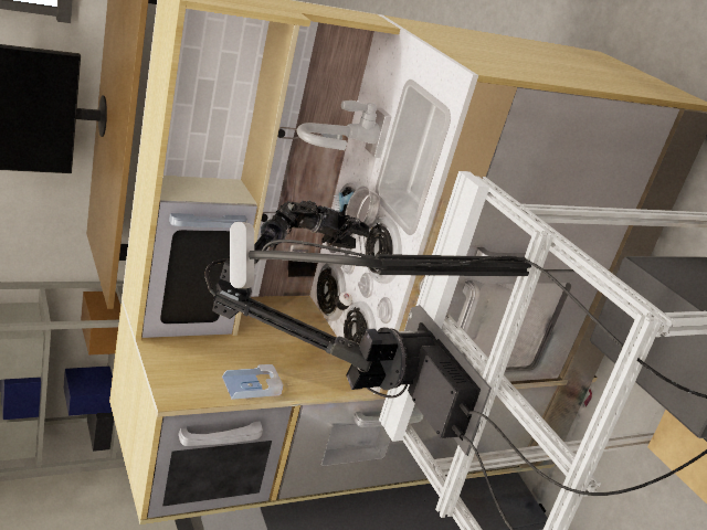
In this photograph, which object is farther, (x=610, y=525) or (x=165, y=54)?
(x=610, y=525)

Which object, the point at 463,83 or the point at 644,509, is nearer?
the point at 463,83

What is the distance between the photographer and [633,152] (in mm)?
1584

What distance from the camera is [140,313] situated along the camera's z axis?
1.589 meters

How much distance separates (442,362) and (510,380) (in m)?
0.659

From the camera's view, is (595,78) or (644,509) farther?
(644,509)

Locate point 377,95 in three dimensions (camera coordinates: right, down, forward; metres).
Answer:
(0.049, -0.351, 1.635)

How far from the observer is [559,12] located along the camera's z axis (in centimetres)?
204.0

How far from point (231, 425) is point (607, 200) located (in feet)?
2.904

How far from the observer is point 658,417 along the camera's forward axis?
1.755 meters

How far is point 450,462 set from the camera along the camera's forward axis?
53.60 inches

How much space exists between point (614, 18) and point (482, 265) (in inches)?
44.27

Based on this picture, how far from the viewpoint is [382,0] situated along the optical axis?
286.9cm

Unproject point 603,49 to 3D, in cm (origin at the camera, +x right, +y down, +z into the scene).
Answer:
(60.3, -52.1, 190.3)

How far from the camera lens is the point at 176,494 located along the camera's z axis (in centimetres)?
157.4

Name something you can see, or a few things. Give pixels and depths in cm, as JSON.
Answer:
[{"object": "tap spout", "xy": [308, 127], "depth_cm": 153.2}, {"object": "grey door", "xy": [234, 457], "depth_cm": 158.7}]

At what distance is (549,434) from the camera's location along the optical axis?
107.4cm

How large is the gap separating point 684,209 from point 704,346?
2.249 feet
